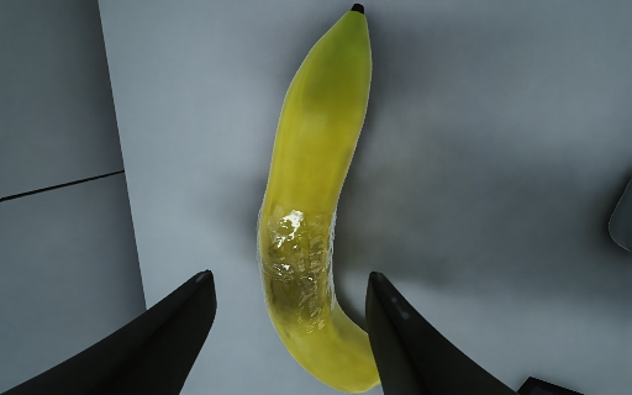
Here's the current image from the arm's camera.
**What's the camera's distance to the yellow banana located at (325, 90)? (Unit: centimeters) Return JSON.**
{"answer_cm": 7.6}

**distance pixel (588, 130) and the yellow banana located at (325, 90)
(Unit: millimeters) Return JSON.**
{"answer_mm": 103}

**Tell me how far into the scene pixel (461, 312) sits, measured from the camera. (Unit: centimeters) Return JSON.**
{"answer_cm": 13.0}

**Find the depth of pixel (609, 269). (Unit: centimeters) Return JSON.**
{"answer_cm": 10.6}

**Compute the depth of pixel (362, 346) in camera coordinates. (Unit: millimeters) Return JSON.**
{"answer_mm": 130}

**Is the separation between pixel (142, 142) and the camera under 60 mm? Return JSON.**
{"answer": false}

